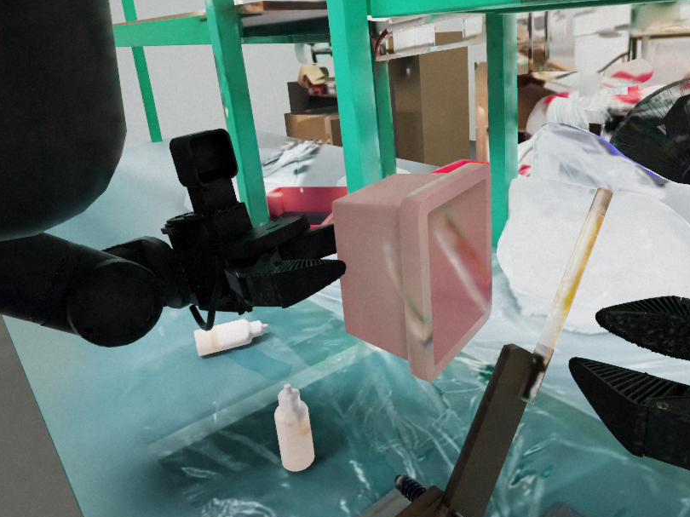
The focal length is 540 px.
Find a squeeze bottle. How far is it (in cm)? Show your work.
Position in the image: (288, 432)
Opposite edges: (277, 429), (309, 425)
Apparent size = √((309 − 277)² + (429 − 425)²) = 32 px
Actual size ≈ 3.4 cm
Depth = focal length × actual size ÷ apparent size = 540 × 3.4 ÷ 32 = 57.4 cm
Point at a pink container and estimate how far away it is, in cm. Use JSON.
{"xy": [394, 232], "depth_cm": 35.2}
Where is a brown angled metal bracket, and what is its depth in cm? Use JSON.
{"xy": [398, 515], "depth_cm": 44.8}
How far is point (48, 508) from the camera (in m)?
1.479
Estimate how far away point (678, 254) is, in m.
0.912
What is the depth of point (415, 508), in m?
0.454
